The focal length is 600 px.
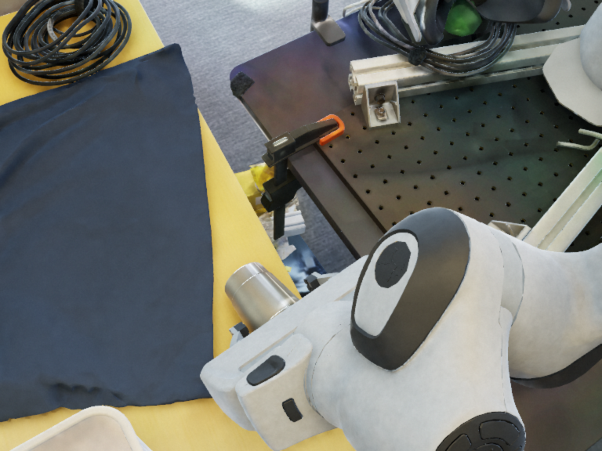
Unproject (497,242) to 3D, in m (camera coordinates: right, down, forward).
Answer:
(0.125, 0.011, 0.382)

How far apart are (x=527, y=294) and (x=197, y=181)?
43.2 cm

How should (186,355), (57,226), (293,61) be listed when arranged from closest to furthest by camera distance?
(186,355)
(57,226)
(293,61)

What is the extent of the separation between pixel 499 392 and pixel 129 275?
0.43 metres

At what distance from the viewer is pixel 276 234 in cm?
89.2

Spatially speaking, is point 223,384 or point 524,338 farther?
point 223,384

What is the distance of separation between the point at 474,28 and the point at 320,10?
20.3cm

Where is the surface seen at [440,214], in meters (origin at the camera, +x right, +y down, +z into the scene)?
(0.090, -0.007, 0.387)

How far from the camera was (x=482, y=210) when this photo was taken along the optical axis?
0.69 meters

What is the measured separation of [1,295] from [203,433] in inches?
10.24

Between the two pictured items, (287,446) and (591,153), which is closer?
(287,446)

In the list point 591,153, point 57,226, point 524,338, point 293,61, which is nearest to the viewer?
point 524,338

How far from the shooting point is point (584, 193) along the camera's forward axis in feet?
2.22

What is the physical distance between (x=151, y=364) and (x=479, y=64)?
51.1cm

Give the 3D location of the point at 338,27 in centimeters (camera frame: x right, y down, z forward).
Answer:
(5.1, -27.3, 82.7)

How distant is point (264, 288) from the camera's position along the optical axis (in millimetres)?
595

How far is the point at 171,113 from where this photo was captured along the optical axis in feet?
2.45

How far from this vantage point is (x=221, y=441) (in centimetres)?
58.2

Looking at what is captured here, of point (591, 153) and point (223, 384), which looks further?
point (591, 153)

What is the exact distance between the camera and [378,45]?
822mm

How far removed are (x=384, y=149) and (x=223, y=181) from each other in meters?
0.20

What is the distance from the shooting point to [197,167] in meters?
0.72

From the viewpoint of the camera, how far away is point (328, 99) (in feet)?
2.55
